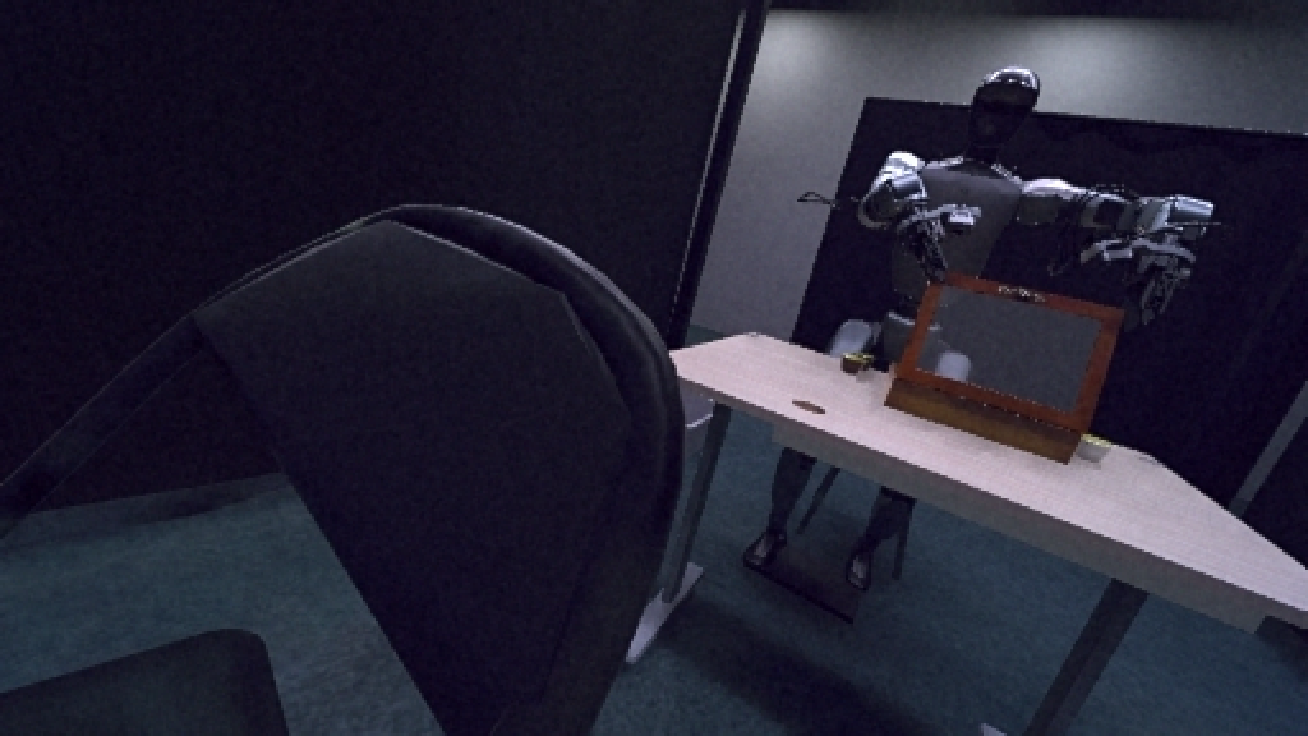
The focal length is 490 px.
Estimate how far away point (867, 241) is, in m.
2.389
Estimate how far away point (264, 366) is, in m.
0.267
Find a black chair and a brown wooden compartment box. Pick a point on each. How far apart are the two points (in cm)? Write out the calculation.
Black chair: at (481, 453), depth ≈ 16.5 cm
Brown wooden compartment box: at (989, 330), depth ≈ 77.1 cm
Offset in the image plane ≈ 58.9 cm
Depth offset = 77.1 - 16.5 = 60.6 cm
Distance = sqrt(offset in the image plane^2 + depth offset^2) = sqrt(58.9^2 + 60.6^2) = 84.5 cm
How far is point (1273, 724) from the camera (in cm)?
123.1
